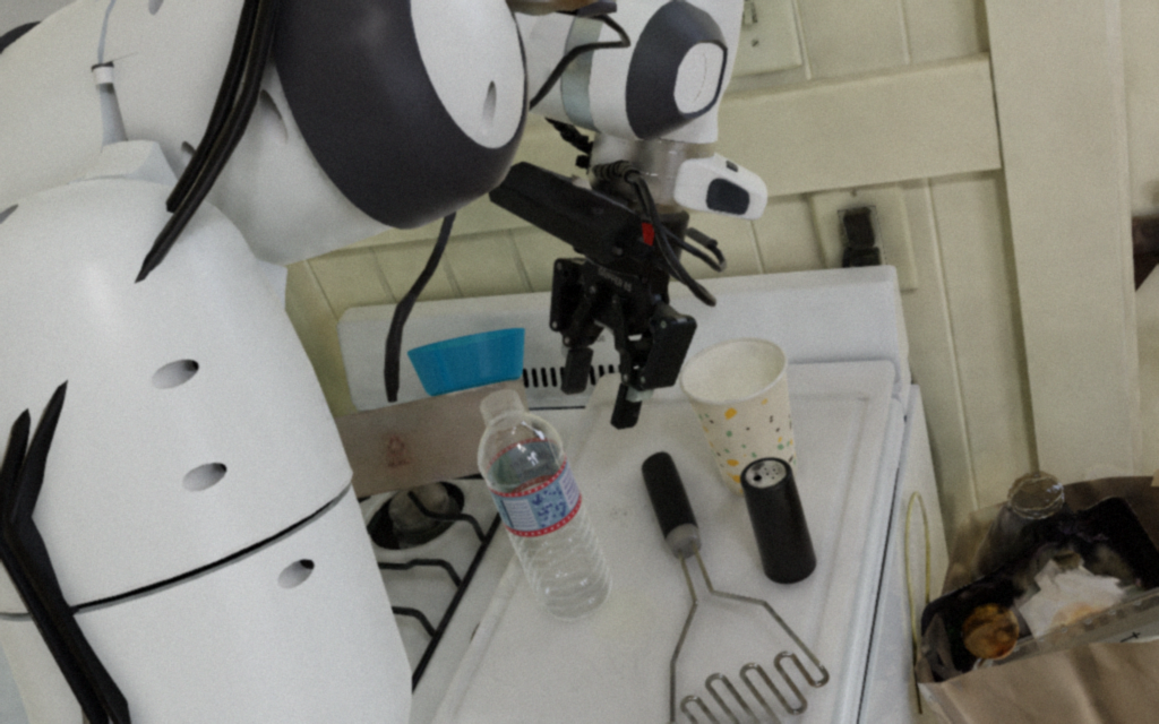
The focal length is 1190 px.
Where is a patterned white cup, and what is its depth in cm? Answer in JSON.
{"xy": [755, 384], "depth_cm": 98.9}
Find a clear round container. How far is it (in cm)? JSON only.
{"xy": [1042, 485], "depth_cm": 107.4}
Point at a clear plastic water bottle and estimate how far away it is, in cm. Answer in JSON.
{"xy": [529, 488], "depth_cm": 84.3}
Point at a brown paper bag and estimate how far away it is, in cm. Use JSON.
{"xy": [1124, 670], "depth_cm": 85.4}
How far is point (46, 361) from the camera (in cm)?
30.8
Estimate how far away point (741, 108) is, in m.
1.05
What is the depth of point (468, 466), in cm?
106.7
